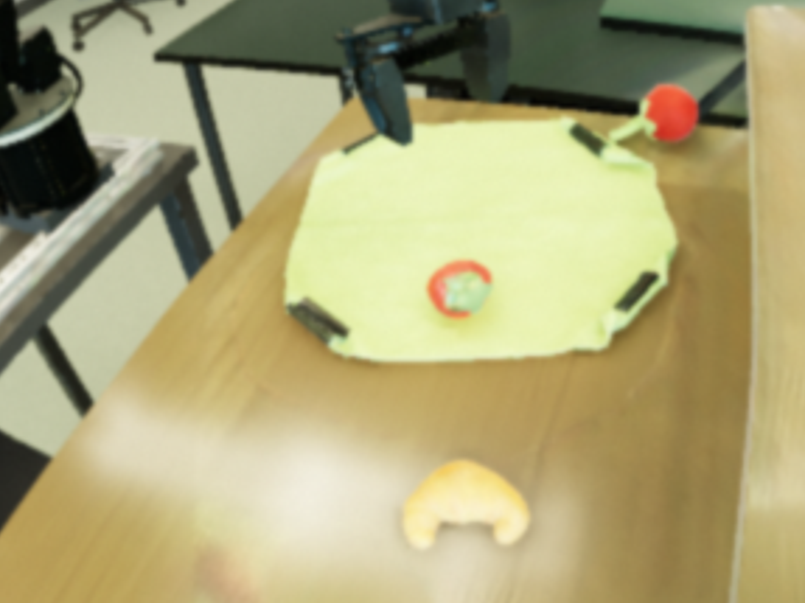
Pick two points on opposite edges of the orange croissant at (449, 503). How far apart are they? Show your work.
Actual size ~ 6.1 cm
Opposite edges: (404, 507), (524, 499)
Size in pixels = sqrt((524 - 404)**2 + (507 - 499)**2) = 120 px
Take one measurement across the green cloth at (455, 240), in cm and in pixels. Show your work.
Actual size ~ 29.5 cm
Opposite edges: (291, 245), (675, 234)
Size in pixels = sqrt((675 - 291)**2 + (245 - 234)**2) = 384 px
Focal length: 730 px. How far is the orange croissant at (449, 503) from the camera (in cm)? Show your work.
Depth = focal length * actual size / size in pixels = 730 * 6.1 / 120 = 37.1 cm
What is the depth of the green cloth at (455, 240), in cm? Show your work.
Depth = focal length * actual size / size in pixels = 730 * 29.5 / 384 = 56.1 cm
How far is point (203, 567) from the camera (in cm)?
33.3
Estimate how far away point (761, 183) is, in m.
0.37
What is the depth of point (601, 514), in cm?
35.6
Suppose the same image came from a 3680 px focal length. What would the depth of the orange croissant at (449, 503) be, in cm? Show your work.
Depth = focal length * actual size / size in pixels = 3680 * 6.1 / 120 = 187.1 cm
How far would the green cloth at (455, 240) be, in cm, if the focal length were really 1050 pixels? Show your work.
Depth = focal length * actual size / size in pixels = 1050 * 29.5 / 384 = 80.7 cm
